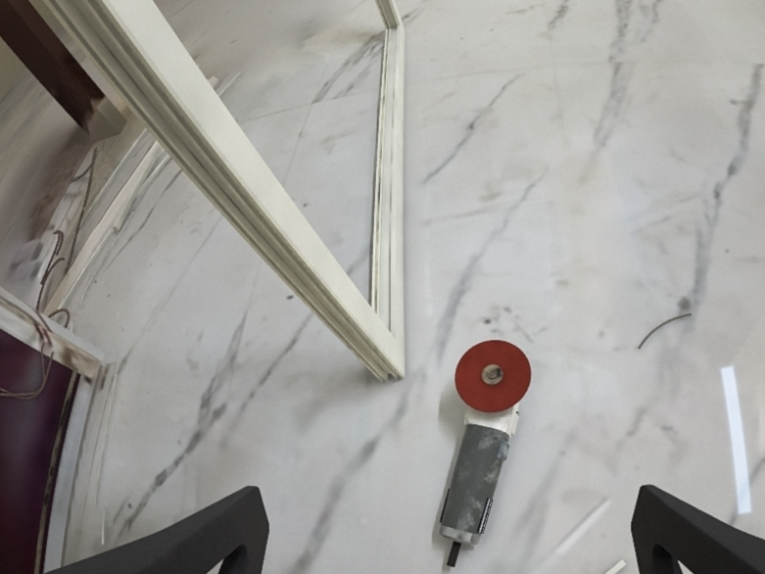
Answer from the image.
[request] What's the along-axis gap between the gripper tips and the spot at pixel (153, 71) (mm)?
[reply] 224 mm
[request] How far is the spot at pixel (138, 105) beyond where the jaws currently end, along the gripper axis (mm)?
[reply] 240 mm
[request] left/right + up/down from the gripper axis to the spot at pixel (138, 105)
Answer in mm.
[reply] Left by 223 mm; up by 125 mm
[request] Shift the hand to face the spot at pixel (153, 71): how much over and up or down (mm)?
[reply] Left by 199 mm; up by 145 mm
